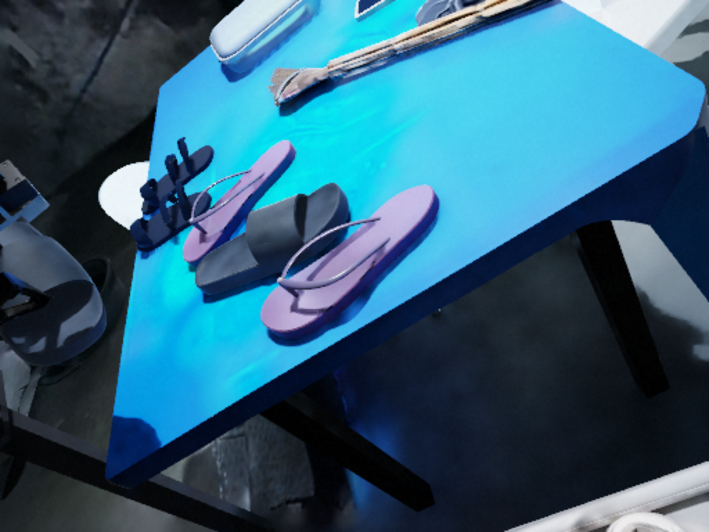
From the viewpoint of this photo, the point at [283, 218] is 0.700 m away.
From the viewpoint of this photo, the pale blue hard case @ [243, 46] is 1.210 m away.
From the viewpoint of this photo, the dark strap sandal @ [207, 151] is 1.081 m away.
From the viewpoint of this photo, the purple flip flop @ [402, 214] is 0.630 m away.
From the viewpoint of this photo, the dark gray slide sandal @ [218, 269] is 0.780 m away.
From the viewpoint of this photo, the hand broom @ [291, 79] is 1.035 m away.
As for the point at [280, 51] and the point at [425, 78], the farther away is the point at [280, 51].
